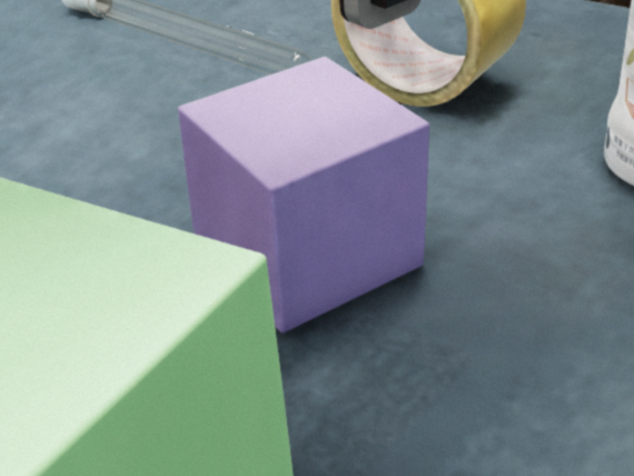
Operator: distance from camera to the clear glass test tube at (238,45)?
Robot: 0.518 m from the camera.
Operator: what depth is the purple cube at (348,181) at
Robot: Somewhere near 0.319 m.
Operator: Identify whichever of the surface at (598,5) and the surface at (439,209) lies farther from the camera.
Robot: The surface at (598,5) is the more distant one.
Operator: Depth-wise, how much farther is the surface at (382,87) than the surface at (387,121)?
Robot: Looks like 0.154 m.
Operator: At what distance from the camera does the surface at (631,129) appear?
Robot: The surface at (631,129) sits about 0.392 m away.
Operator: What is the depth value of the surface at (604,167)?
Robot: The depth is 0.421 m.
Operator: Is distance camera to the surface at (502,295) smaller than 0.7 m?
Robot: Yes.
